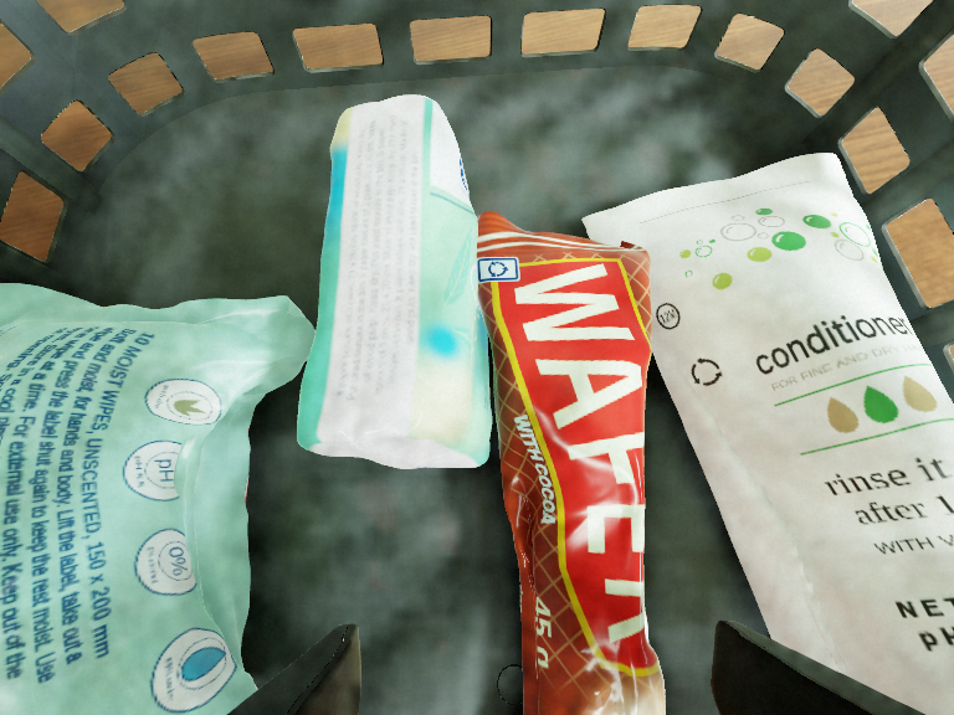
measured fingertip distance to the surface at 708,93: 17.8 centimetres
left or right from the jaws to the surface at 862,32: Right
the surface at 496,216 forward separation from the gripper tips along the gripper's axis: 4.5 centimetres
lens-to-surface at 862,32 distance: 11.4 centimetres
the surface at 496,216 vertical displacement from gripper boresight, wrist camera: 8.4 centimetres up
